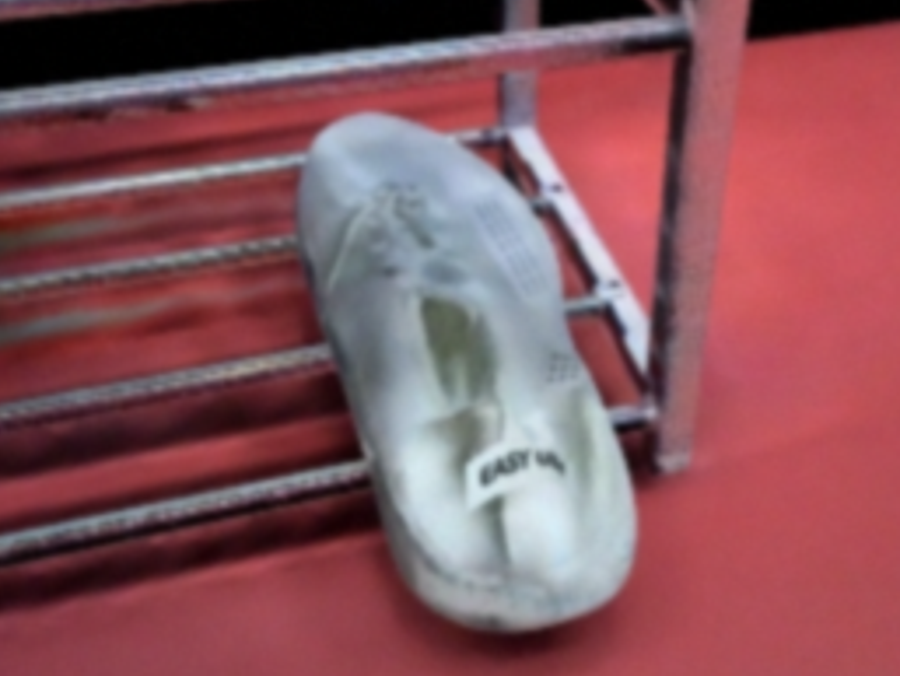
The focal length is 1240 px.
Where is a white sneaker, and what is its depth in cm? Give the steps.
Position in the image: (425, 264)
Edges: (349, 402), (570, 333)
Size in the image = √((570 - 349)² + (402 - 333)²) = 232 px
Real size ≈ 8.4 cm
Distance from the camera = focal length × real size / size in the image = 1240 × 8.4 / 232 = 44.9 cm
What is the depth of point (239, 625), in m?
0.433
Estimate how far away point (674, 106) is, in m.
0.394
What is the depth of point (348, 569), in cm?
45.4
